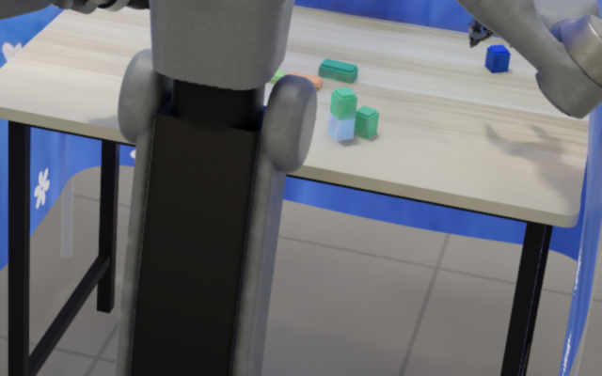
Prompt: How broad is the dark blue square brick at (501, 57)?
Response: 0.04 m

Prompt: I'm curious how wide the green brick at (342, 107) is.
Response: 0.04 m

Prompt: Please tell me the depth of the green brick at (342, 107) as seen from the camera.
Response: 2.78 m

